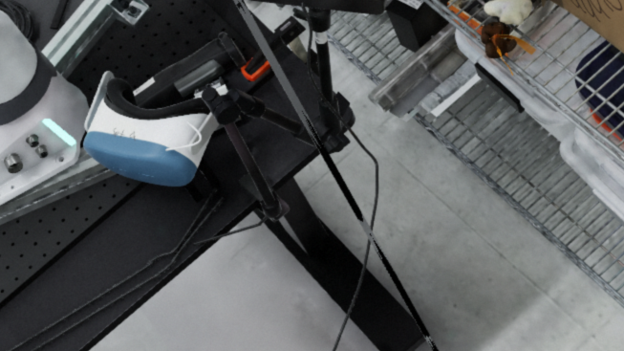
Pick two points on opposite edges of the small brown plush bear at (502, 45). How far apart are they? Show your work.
Actual size ~ 4.2 cm
Edges: (492, 58), (511, 35)
Size in the image = sqrt((511 - 492)**2 + (58 - 35)**2) = 30 px
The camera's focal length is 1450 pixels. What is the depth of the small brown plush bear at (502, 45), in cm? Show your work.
Distance = focal length * actual size / size in the image = 1450 * 4.2 / 30 = 203.0 cm
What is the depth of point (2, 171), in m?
2.02
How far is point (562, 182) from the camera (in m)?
2.72
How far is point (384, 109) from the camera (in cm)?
270.3
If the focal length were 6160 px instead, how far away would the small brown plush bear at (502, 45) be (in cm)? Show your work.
Distance = focal length * actual size / size in the image = 6160 * 4.2 / 30 = 862.4 cm
